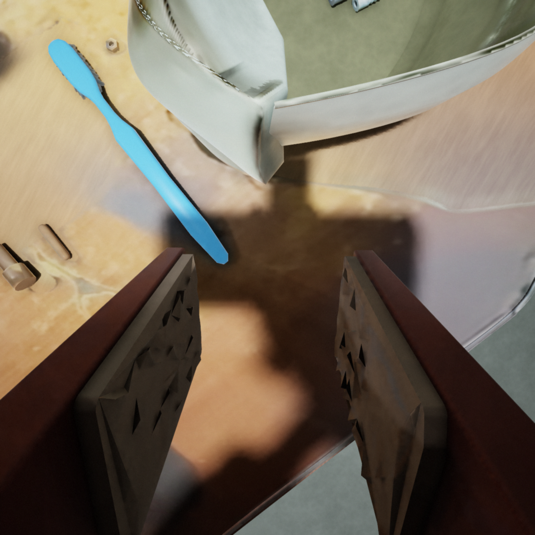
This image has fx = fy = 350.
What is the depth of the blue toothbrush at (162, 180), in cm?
21.7
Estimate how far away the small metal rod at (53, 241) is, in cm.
22.6
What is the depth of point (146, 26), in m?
0.112
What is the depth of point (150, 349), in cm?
4.3
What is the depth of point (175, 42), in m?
0.110
